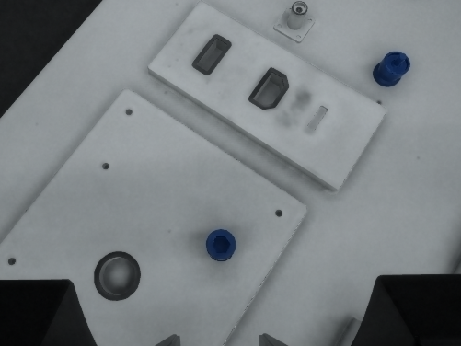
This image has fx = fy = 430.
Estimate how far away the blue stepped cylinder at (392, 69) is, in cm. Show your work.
True span ≈ 1.4 cm
Edges: (382, 59), (401, 78)
Apparent span = √((401 − 382)² + (78 − 59)²) = 27 px
Distance from the camera = focal length × true span ÷ apparent span = 430 × 1.4 ÷ 27 = 22.3 cm
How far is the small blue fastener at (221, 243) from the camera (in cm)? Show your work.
True span ≈ 1.3 cm
Edges: (221, 229), (221, 260)
Apparent span = 260 − 229 = 31 px
Distance from the camera = focal length × true span ÷ apparent span = 430 × 1.3 ÷ 31 = 18.0 cm
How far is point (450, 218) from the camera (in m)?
0.212
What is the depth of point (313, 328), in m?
0.199
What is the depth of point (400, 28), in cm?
24.3
